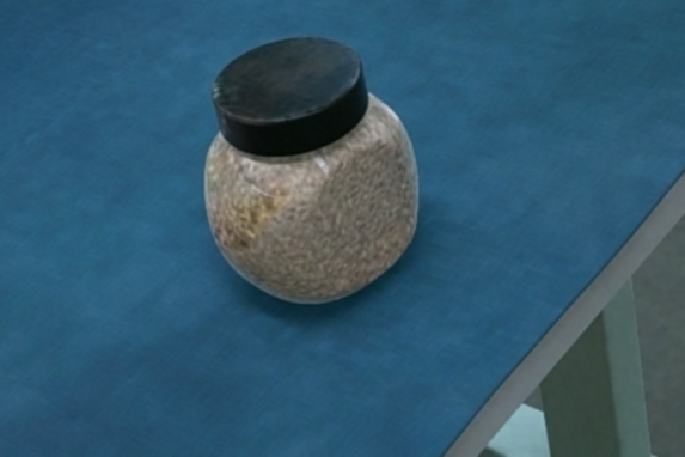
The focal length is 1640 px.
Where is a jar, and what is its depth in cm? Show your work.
Pixel: (368, 189)
Endpoints: (212, 233), (418, 178)
Size in the image = √((418 − 212)² + (233 − 178)²) = 213 px
True size ≈ 9.3 cm
Distance from the camera = focal length × true size / size in the image = 1640 × 9.3 / 213 = 71.6 cm
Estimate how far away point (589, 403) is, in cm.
146.9
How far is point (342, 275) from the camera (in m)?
0.702
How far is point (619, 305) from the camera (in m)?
1.410
